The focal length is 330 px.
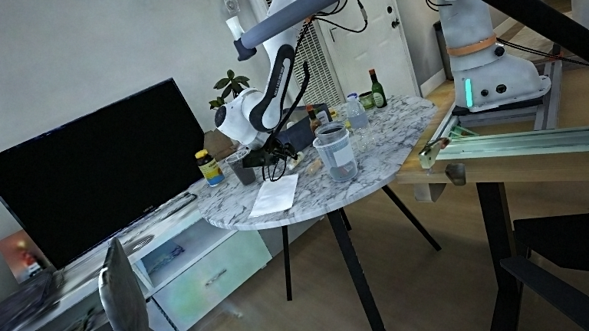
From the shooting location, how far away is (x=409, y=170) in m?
0.837

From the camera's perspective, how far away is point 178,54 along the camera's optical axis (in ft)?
6.731

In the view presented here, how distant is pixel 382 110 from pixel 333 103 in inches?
47.39

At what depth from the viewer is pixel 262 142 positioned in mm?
1107

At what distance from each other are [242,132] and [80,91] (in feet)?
4.076

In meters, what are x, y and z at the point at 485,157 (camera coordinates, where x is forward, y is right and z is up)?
(0.758, 0.436, 0.018)

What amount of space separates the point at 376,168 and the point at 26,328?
148.1cm

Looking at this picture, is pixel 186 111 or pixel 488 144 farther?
pixel 186 111

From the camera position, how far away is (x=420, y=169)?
0.820m

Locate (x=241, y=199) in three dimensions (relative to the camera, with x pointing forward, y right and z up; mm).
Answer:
(1218, -196, -125)

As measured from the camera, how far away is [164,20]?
1.989m

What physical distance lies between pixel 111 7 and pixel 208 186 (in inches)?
46.88

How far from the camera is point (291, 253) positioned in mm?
2090

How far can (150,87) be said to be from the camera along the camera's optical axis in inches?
69.46

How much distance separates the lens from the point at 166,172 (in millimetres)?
1812

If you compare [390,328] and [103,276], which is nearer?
[103,276]

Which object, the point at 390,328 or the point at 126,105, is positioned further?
the point at 126,105
